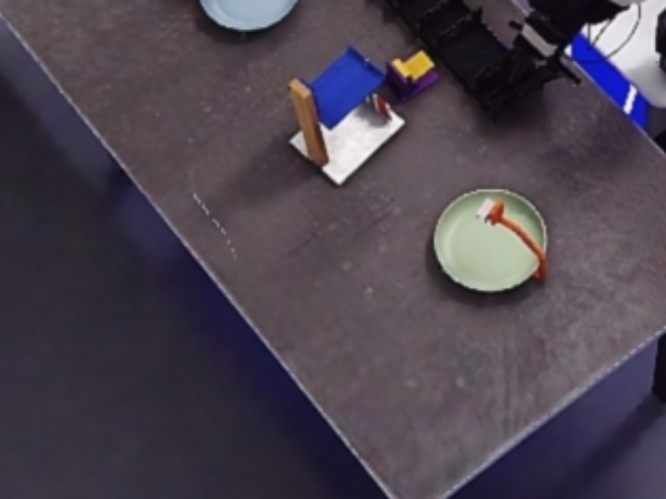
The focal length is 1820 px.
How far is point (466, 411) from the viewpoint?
10.079 feet

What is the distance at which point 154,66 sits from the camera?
341.3 cm

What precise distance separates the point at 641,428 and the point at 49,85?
160.2 centimetres

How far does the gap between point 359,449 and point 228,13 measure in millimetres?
897

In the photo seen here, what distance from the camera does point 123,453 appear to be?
12.826 ft

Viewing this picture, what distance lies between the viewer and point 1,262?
4126mm

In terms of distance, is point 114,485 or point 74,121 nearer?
point 114,485

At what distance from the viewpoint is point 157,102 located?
3382 mm

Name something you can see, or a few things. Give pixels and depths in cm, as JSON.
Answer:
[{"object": "stand", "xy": [325, 110], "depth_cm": 314.5}, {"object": "black plate rack", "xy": [458, 30], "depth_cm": 333.8}]

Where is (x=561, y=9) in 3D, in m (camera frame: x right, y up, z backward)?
(0.392, 0.412, -3.096)

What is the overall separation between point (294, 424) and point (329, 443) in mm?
89

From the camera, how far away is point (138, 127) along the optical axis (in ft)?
11.039

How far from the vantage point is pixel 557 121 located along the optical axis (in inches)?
128.79

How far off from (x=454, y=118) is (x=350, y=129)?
189mm

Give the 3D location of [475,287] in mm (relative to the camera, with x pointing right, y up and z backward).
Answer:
(246, -66, -3142)

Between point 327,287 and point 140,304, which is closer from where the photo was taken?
point 327,287

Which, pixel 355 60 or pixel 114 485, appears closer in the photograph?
pixel 355 60

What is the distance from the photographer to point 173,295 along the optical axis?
4044 millimetres
